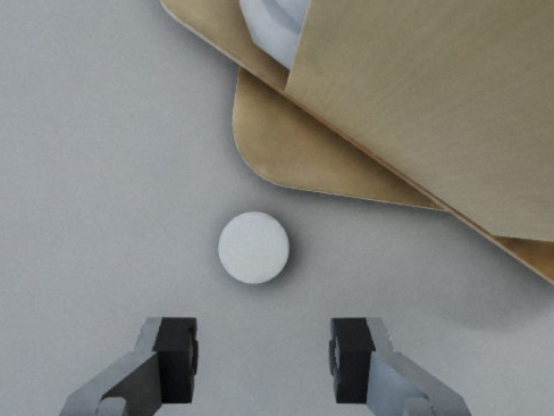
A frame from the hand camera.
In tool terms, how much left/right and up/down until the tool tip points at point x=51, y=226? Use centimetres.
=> left: 8.9 cm, up: 0.3 cm
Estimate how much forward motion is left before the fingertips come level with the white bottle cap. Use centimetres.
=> approx. 5.3 cm
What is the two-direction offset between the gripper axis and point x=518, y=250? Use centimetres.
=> right: 9.7 cm, up: 0.5 cm
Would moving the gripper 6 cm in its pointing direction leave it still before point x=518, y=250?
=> no
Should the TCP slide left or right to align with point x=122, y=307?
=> left
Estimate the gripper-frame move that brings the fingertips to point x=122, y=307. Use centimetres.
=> left: 5.9 cm, down: 2.7 cm, forward: 5.1 cm
